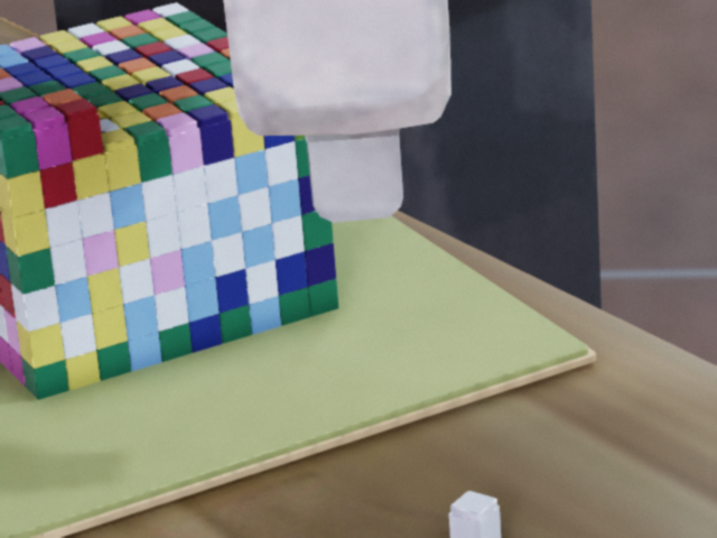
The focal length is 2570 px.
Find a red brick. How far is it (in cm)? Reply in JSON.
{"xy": [82, 121], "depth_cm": 58.1}
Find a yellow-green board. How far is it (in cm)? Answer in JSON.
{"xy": [364, 371], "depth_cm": 60.2}
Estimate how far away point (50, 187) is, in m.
0.58
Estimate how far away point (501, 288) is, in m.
0.64
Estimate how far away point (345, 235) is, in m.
0.67
